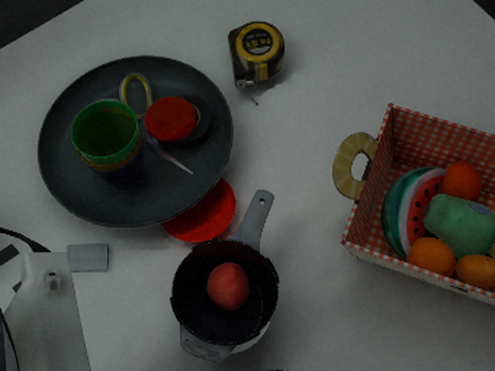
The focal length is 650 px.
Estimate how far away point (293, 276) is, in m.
0.776
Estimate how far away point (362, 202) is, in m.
0.717
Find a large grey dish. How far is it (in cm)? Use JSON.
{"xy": [99, 207], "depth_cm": 81.1}
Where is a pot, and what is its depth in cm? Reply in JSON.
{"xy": [212, 323], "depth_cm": 75.3}
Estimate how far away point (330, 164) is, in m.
0.827
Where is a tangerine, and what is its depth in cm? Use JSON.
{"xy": [465, 187], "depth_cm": 74.4}
